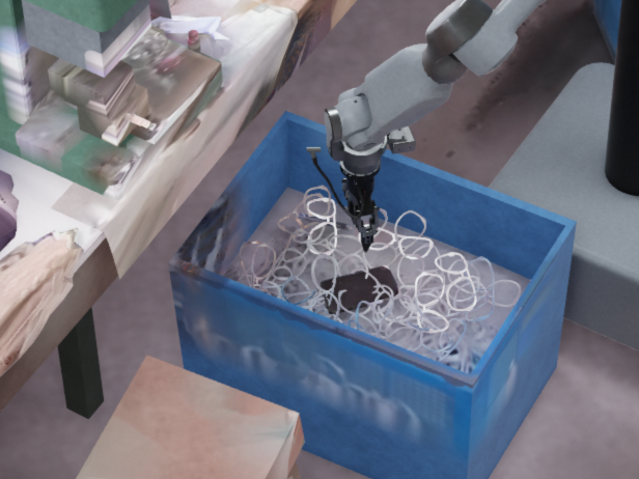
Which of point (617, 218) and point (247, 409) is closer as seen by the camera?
point (247, 409)

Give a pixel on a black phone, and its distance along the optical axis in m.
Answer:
(353, 287), 4.465 m

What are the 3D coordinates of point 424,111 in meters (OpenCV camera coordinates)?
(0.169, -0.206, 4.039)

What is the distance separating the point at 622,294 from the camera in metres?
4.603

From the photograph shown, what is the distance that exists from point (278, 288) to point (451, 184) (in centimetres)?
36.4

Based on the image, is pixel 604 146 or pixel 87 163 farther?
pixel 604 146

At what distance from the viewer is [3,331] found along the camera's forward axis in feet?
12.400

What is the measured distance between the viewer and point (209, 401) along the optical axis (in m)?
4.032

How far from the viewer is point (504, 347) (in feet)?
14.141

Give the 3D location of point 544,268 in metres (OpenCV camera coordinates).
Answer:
(0.390, 0.050, 4.372)

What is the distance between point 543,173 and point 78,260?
1.143 meters

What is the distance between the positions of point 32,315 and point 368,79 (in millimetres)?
691

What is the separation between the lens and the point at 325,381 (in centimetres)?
441.9

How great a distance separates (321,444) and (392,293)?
338 millimetres

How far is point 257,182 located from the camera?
459.9cm

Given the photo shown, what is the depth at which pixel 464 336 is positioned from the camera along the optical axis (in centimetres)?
443.4

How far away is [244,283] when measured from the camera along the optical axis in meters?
4.535

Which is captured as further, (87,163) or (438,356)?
(438,356)

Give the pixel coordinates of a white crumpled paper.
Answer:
(204, 23)
